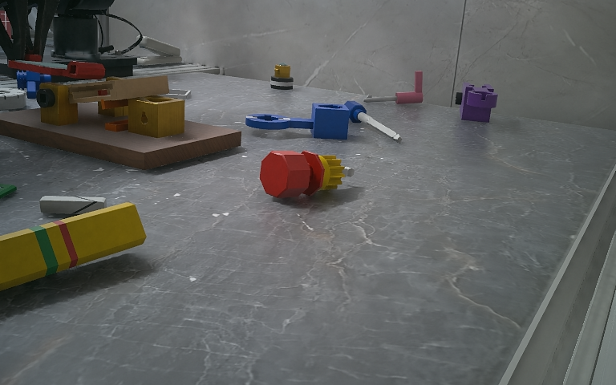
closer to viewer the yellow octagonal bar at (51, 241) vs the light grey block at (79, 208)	The yellow octagonal bar.
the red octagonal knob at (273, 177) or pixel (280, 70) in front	The red octagonal knob at (273, 177).
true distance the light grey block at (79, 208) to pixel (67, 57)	63 cm.
